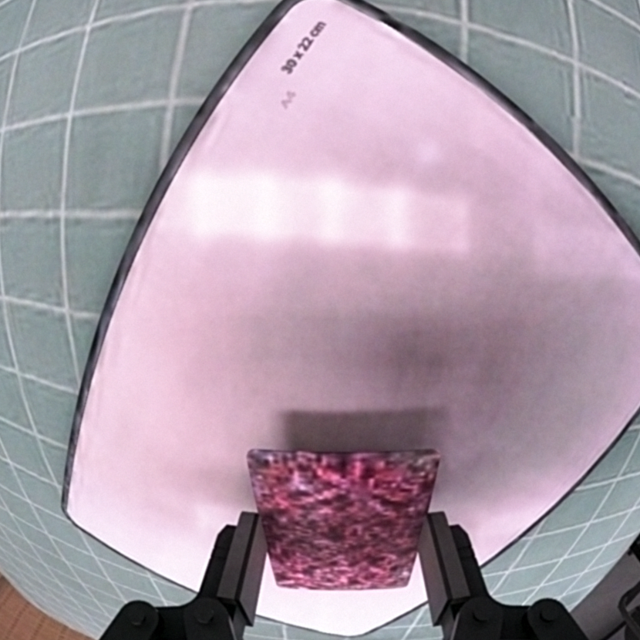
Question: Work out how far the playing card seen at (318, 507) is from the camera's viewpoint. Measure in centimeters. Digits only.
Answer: 10.3

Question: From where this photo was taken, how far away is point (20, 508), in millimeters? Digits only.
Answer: 175

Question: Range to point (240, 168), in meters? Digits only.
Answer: 0.094

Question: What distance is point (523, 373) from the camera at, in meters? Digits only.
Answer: 0.112

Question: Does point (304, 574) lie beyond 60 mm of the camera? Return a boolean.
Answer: true

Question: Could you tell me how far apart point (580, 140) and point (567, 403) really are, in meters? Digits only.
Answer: 0.103

